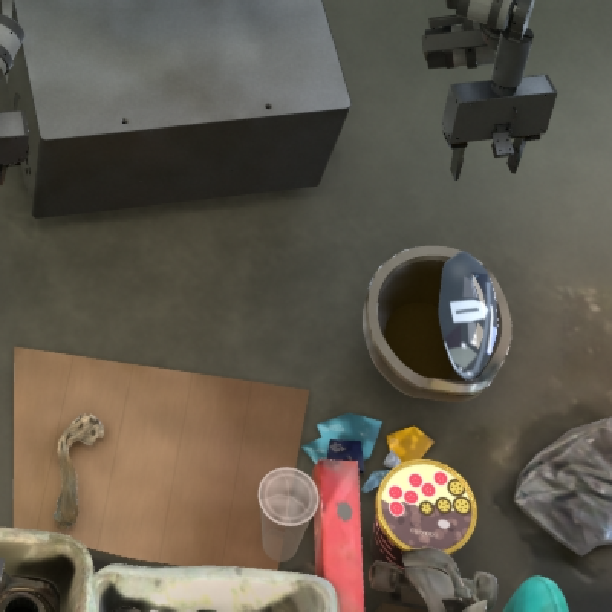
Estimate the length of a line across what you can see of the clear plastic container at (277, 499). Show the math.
Actual size ≈ 8.3 cm
Opposite edges: (261, 514), (313, 514)
Size in the image = 313 - 261 = 52 px
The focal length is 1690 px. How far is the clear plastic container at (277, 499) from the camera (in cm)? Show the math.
Distance from the camera = focal length · actual size / size in the image = 1690 · 8.3 / 52 = 269.8 cm
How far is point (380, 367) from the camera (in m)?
2.874
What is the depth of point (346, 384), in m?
3.008
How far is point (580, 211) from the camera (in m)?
3.230
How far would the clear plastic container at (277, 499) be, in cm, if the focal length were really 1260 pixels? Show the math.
Distance from the camera = focal length · actual size / size in the image = 1260 · 8.3 / 52 = 201.1 cm
